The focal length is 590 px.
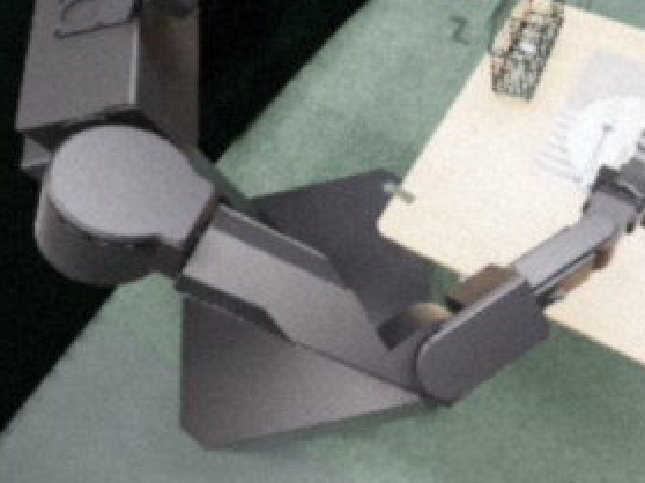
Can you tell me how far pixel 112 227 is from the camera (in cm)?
55.5

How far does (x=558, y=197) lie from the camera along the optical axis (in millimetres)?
947

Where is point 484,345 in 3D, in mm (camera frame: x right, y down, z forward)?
(177, 118, 639)

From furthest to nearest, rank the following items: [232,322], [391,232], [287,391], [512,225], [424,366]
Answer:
[232,322], [287,391], [391,232], [512,225], [424,366]

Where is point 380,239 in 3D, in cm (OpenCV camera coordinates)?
(14.1, -0.5, 147.6)

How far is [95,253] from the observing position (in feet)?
1.892

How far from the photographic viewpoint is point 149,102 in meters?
0.616

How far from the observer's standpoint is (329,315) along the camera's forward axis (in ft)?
2.061

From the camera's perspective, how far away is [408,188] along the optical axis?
1.046m

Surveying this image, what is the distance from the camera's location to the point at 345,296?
62.9 cm

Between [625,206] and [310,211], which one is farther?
[310,211]

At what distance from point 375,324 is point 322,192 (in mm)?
390

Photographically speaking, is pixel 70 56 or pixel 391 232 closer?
pixel 70 56

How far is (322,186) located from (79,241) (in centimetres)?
105.0

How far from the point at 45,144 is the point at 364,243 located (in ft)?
3.035

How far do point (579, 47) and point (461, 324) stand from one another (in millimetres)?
711

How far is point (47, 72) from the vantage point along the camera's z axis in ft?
2.093
